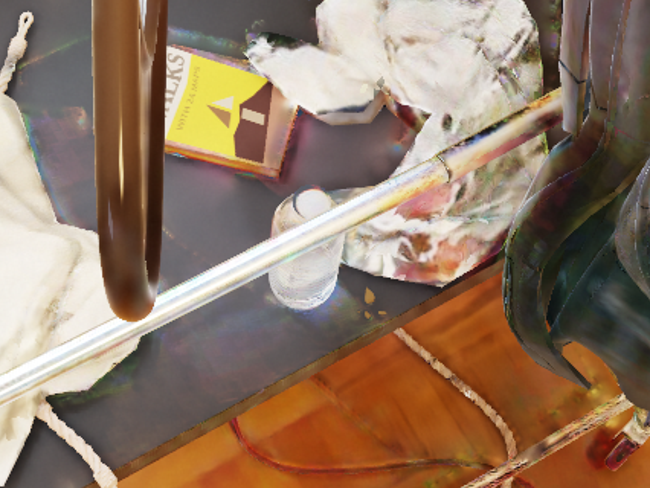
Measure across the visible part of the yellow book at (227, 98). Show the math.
True size ≈ 11.1 cm
Endpoints: (213, 164), (237, 58)
Size in the image = √((237 − 213)² + (164 − 58)²) = 109 px
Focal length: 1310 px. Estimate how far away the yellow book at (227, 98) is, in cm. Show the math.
Depth = focal length × true size ÷ size in the image = 1310 × 11.1 ÷ 109 = 133.4 cm
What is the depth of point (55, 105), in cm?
128.6
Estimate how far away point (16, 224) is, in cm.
119.4
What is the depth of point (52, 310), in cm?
114.4
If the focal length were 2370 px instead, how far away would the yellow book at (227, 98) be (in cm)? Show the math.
Depth = focal length × true size ÷ size in the image = 2370 × 11.1 ÷ 109 = 241.3 cm
